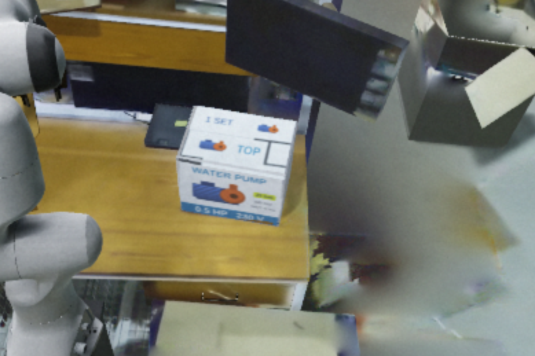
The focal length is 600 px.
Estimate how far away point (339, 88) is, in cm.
149.7
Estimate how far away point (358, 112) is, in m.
1.527
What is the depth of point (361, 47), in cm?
137.5
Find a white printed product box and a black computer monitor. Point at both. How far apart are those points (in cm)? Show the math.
White printed product box: pixel (226, 169), depth ≈ 155.3 cm
Black computer monitor: pixel (350, 83), depth ≈ 146.8 cm
Gap across the image ≈ 38.5 cm
Depth gap = 155.3 − 146.8 = 8.5 cm
Total distance = √(gap across the image² + depth gap²) = √(38.5² + 8.5²) = 39.4 cm
